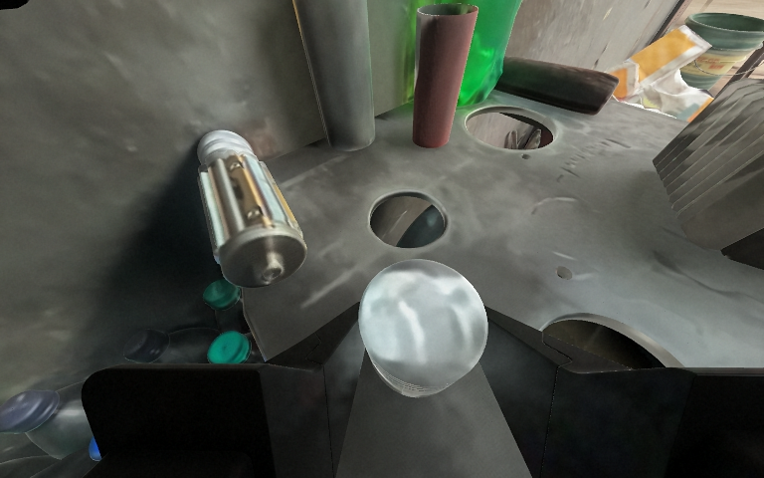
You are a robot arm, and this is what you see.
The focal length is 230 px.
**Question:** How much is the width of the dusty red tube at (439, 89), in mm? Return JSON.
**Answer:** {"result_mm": 41}

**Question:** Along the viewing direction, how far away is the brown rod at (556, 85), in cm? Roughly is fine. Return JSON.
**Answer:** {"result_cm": 27}

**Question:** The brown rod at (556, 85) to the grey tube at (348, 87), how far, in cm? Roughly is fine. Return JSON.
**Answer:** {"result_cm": 24}

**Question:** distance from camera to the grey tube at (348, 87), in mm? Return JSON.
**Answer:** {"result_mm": 196}

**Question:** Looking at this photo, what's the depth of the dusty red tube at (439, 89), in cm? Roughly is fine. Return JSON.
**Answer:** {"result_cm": 19}

